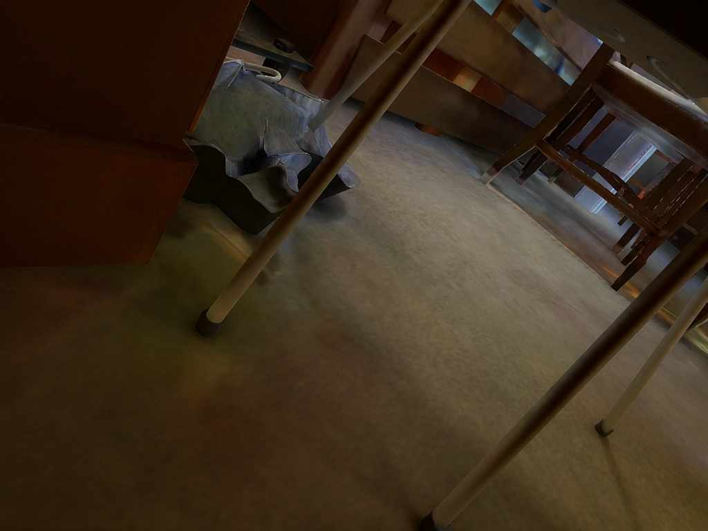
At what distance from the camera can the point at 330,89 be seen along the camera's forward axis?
1.291m

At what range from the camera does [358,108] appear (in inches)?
56.33

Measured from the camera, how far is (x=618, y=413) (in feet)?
2.232

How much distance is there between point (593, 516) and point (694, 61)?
467 millimetres

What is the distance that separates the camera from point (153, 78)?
349mm

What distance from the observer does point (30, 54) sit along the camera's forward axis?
0.964 ft

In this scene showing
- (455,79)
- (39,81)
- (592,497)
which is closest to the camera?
(39,81)

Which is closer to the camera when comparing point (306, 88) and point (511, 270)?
point (511, 270)

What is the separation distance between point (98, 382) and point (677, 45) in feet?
1.389

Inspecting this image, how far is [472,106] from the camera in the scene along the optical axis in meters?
1.718

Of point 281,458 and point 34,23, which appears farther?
point 281,458

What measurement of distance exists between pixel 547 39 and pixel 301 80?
3.038 feet

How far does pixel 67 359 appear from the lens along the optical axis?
35.2 centimetres

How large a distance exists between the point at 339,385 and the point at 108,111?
302mm

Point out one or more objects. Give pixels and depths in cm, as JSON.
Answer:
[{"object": "dining chair", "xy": [631, 104], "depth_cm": 134.7}]

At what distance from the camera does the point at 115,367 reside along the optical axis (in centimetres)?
36.8

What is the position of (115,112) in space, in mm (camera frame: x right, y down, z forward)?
(-164, -105, 350)

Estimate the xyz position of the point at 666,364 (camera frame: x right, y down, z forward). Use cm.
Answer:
(71.1, 22.4, 116.1)
